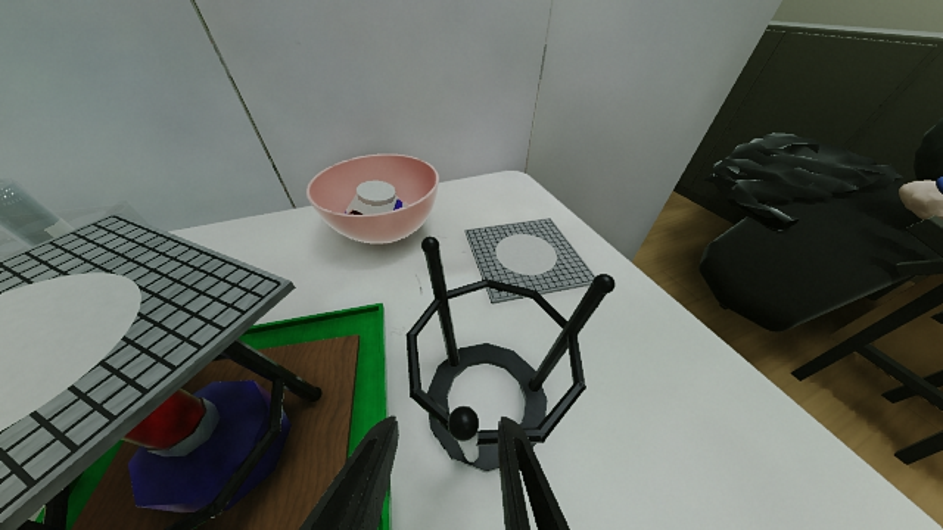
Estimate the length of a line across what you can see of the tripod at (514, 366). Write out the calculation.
Real size: about 10.0 cm
Opposite edges: (406, 343), (584, 381)
Size in pixels = sqrt((584 - 406)^2 + (381 - 343)^2) = 182 px
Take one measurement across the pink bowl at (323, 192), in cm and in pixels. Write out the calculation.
Real size: about 14.0 cm
Opposite edges: (308, 198), (435, 198)
Size in pixels = 435 - 308 = 127 px
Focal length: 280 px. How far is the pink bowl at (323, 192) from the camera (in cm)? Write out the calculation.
Distance from the camera = focal length * real size / size in pixels = 280 * 14.0 / 127 = 30.9 cm
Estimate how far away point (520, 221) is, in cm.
40.0
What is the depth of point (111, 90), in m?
0.28
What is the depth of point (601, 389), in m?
0.23
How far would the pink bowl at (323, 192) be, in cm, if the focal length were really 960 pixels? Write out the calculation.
Distance from the camera = focal length * real size / size in pixels = 960 * 14.0 / 127 = 105.8 cm
